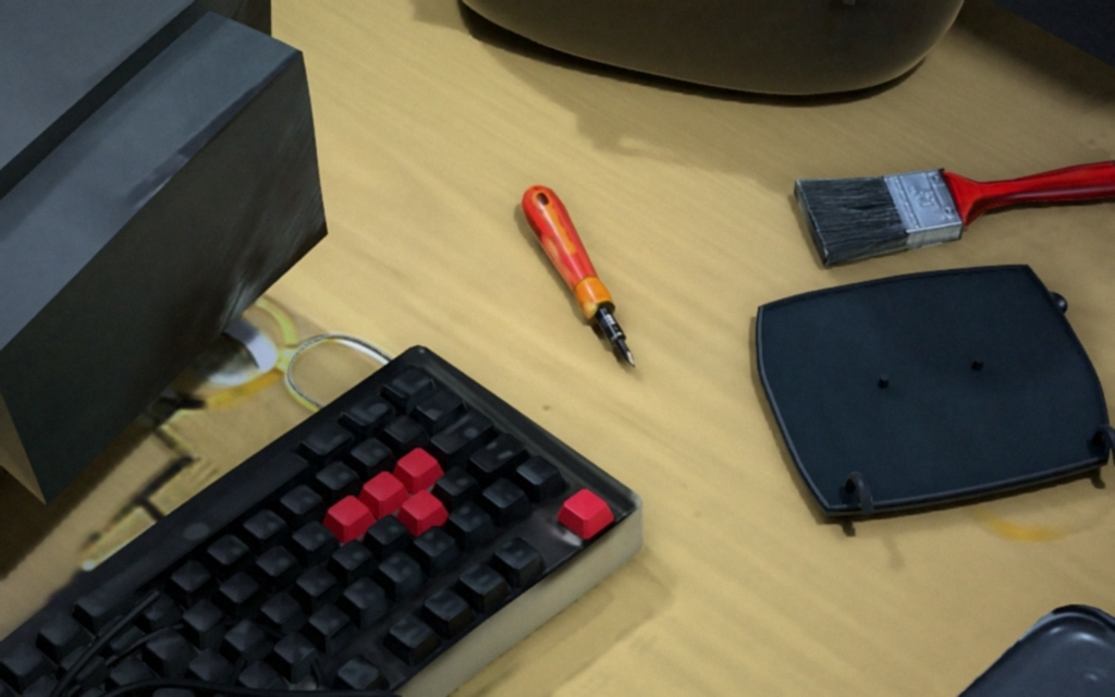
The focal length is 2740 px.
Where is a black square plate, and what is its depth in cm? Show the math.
Pixel: (944, 386)
Edges: (773, 416), (1089, 358)
Span in pixels = √((1089 − 773)² + (416 − 358)²) = 321 px
Real span ≈ 14.7 cm
Distance = focal length × real span / span in pixels = 2740 × 14.7 / 321 = 125.5 cm
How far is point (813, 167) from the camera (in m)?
1.311
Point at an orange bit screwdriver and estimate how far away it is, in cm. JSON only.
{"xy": [558, 245], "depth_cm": 125.2}
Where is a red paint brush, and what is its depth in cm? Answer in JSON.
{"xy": [835, 209], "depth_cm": 127.4}
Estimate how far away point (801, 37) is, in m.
1.285
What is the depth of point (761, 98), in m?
1.342
